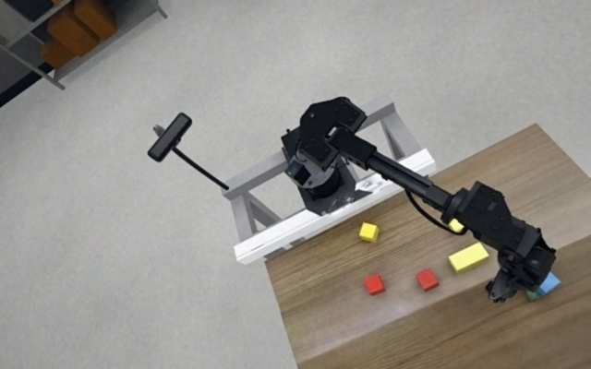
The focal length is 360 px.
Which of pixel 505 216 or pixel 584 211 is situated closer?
pixel 505 216

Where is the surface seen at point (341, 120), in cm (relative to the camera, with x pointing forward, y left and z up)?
(49.5, -6.3, 8.9)

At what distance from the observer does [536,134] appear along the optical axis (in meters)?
0.699

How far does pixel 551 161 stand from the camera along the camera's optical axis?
66.6cm

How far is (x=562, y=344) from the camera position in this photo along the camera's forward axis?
548 millimetres

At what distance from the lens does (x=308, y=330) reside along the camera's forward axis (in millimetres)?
716

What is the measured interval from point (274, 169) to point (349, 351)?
48.0 centimetres

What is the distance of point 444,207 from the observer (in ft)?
1.377

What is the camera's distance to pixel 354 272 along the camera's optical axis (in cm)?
72.9

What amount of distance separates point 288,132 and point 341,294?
0.423 m

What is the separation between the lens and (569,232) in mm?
607

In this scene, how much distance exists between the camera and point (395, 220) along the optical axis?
2.428 feet

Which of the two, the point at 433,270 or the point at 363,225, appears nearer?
the point at 433,270

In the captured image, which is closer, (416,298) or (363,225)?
(416,298)

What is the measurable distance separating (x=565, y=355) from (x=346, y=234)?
1.333 feet

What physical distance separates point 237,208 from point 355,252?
38.1 centimetres

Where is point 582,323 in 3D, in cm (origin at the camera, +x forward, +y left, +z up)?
(54.9, -44.1, -21.4)
